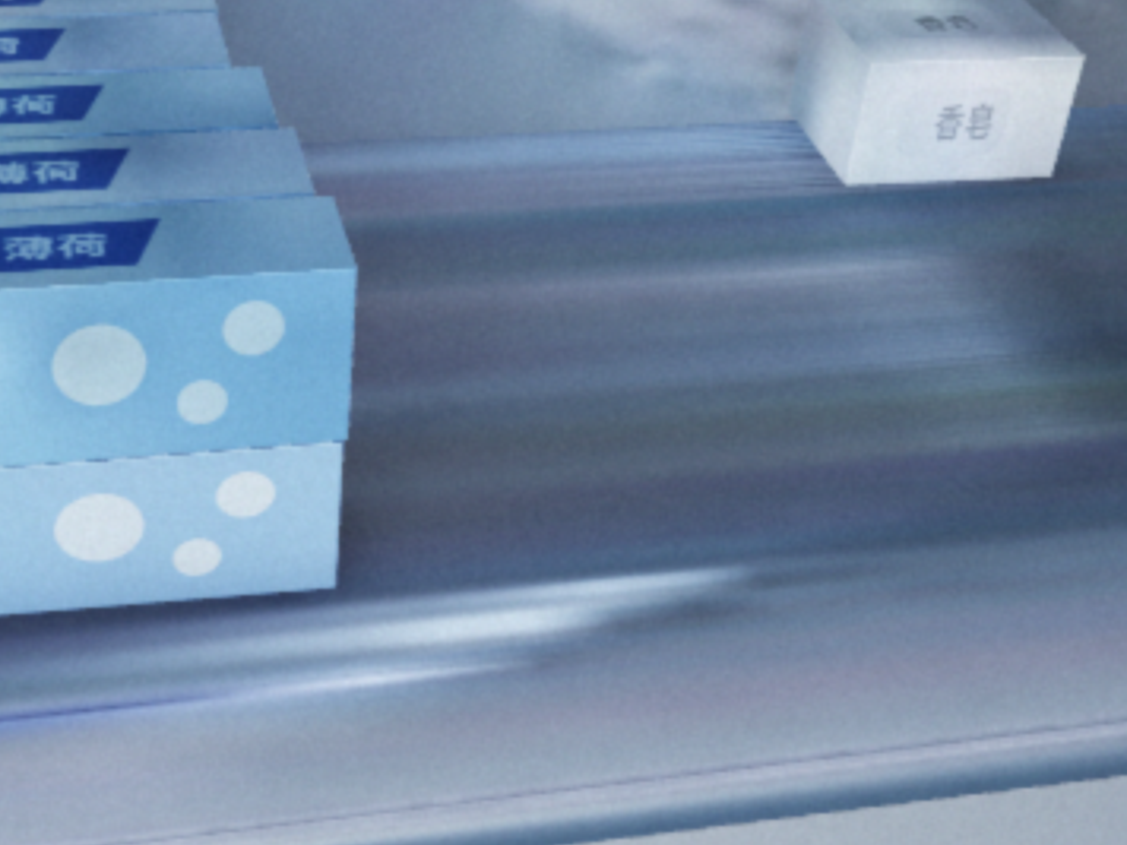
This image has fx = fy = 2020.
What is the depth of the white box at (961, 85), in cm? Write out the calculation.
True span: about 8.5 cm
Opposite edges: (791, 89), (1075, 83)
Span in pixels = sqrt((1075 - 791)^2 + (89 - 83)^2) = 284 px
Distance = focal length * true span / span in pixels = 2020 * 8.5 / 284 = 60.5 cm
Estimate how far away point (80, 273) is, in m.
0.384
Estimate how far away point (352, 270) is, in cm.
39.1
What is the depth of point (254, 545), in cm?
42.4
